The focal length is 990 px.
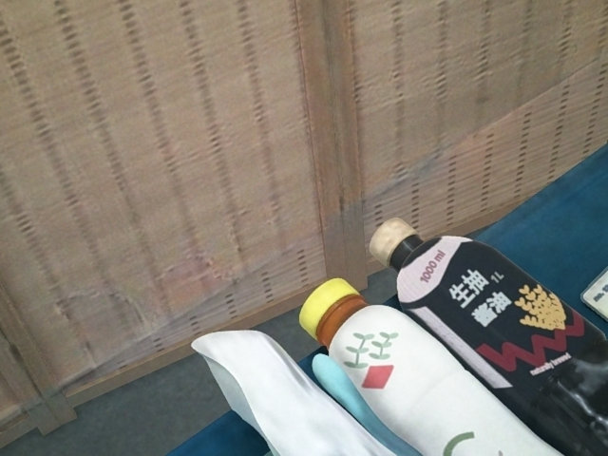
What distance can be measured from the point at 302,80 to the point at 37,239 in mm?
384

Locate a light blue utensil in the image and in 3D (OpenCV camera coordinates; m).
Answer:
[346,392], at (0.025, 0.097, 0.586)

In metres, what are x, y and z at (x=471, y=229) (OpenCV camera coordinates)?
(0.274, 0.002, 1.627)

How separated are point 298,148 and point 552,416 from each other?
2.642ft

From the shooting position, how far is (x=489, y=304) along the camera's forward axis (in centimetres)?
60.1

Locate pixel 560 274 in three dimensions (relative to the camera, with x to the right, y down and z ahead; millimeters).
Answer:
(177, 32, 688)

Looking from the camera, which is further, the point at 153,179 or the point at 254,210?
the point at 254,210

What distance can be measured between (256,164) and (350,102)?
148 mm

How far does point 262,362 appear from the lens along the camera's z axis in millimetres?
556

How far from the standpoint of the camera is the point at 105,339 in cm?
142.8

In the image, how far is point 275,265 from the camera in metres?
1.483

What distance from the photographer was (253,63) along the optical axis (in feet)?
3.886

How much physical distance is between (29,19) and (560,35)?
0.737 m

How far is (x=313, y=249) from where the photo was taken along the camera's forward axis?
1.498 metres

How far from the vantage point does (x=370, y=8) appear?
1205 mm

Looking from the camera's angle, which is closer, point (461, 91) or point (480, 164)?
point (461, 91)

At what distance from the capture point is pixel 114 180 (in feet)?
3.994

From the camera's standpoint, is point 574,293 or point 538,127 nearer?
point 574,293
